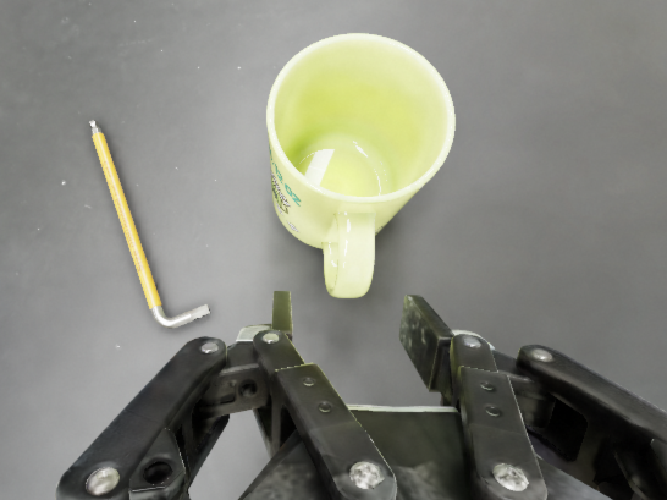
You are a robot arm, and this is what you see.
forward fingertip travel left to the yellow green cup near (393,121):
0.089 m.
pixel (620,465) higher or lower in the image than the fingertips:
Lower.
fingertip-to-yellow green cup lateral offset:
0.039 m right.
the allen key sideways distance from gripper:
0.116 m left.
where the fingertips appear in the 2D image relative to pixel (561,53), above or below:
Below.
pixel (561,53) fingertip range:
0.285 m.
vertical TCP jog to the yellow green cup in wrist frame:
0.080 m up.
